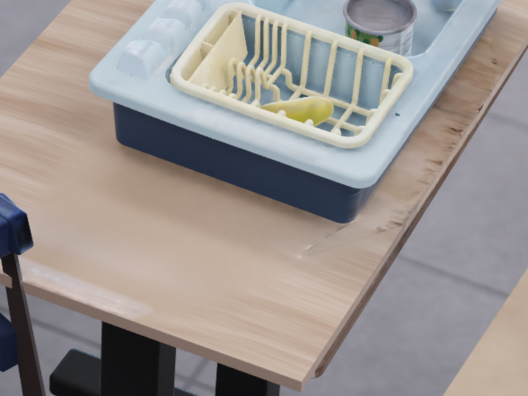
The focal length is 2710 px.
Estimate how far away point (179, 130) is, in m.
2.33
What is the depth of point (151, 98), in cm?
229.4
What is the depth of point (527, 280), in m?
2.34
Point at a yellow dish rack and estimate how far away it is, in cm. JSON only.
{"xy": [198, 66], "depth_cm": 235.8}
